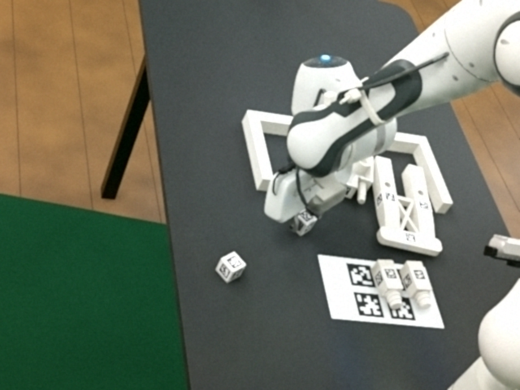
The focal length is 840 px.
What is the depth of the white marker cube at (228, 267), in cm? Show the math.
True size ≈ 4.0 cm
Edges: (221, 275), (240, 258)
Size in pixels = √((240 − 221)² + (275 − 258)²) = 25 px
Depth = focal length × true size ÷ size in pixels = 840 × 4.0 ÷ 25 = 134.4 cm
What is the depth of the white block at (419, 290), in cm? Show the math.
True size ≈ 8.9 cm
Edges: (407, 260), (426, 308)
Size in pixels = √((426 − 407)² + (308 − 260)²) = 52 px
Depth = focal length × true size ÷ size in pixels = 840 × 8.9 ÷ 52 = 143.8 cm
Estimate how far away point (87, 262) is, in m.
2.17
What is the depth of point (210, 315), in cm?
128.0
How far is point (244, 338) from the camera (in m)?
1.27
